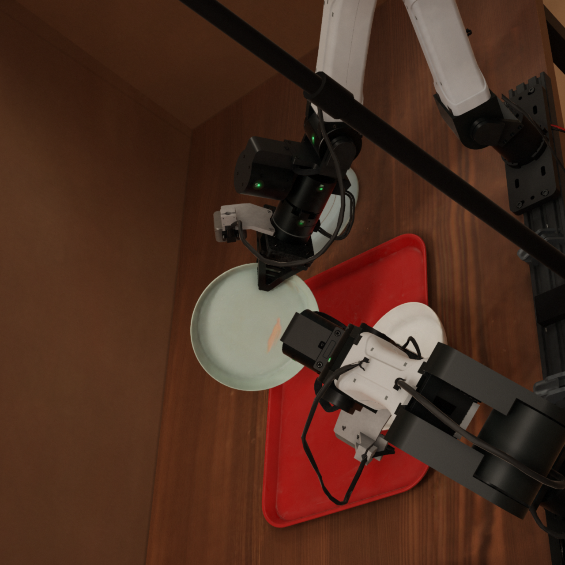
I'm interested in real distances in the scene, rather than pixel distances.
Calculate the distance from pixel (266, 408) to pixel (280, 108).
As the crow flies, pixel (266, 408) to pixel (280, 108) is 0.64m.
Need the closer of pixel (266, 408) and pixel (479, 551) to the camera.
Looking at pixel (266, 408) and pixel (479, 551), what sits nearer the lens is pixel (479, 551).
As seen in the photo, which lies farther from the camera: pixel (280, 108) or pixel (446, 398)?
As for pixel (280, 108) and pixel (446, 398), the farther away is pixel (280, 108).
